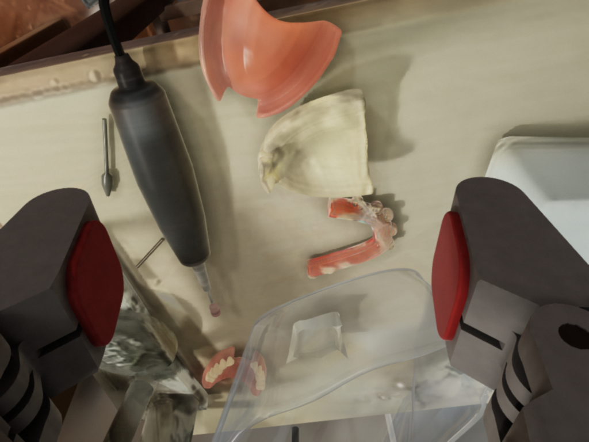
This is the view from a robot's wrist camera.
**The pink denture seen at (314, 266) vs the grinding bur seen at (107, 182): is the first one nearer the camera?**
no

**depth of the grey rotary handpiece seen at (156, 128)
Report lengths in centimeters. Reply in plain English.**
Depth: 19.6 centimetres.

**Could you estimate how far point (23, 335) is from the camera (centimeters)? Reply in plain English.**
It's about 9.7 centimetres away.

**distance camera the cream plaster dental cast seen at (322, 129)
Report lengths in centimeters. Reply in plain English.**
Looks like 20.3 centimetres.

**Check if point (96, 305) is closer to camera than point (106, 167).**
yes

**Find the depth of point (360, 259). Report lengths in centimeters. Reply in plain English.**
Somewhere near 27.1 centimetres.

